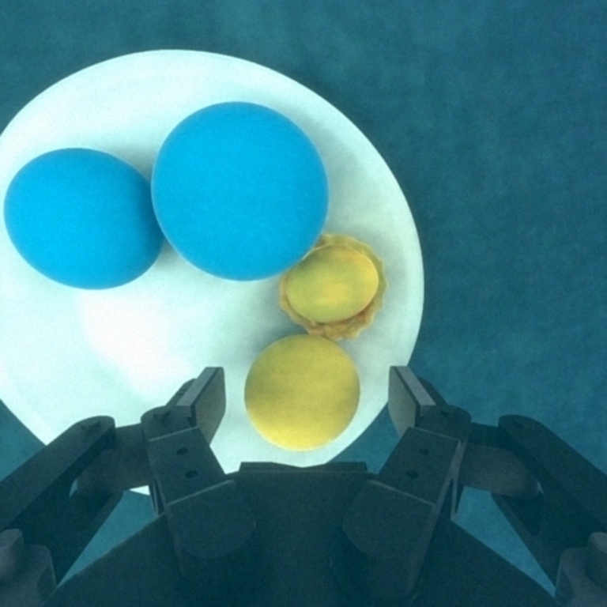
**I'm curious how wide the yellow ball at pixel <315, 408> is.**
0.047m

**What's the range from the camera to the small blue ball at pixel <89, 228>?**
0.109m

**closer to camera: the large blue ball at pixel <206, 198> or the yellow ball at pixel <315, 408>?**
the large blue ball

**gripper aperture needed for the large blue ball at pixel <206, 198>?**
0.056m

